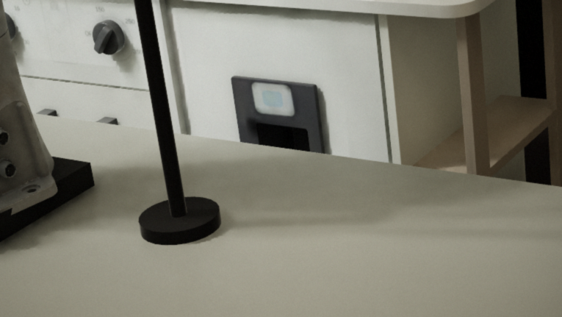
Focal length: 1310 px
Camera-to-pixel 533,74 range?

Close to 238 centimetres.

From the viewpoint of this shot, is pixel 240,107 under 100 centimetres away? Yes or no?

no

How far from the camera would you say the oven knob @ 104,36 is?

Approximately 148 centimetres.

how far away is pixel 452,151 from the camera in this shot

Pixel 452,151 sits about 138 centimetres away.

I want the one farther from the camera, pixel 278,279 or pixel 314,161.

Pixel 314,161 is more distant.

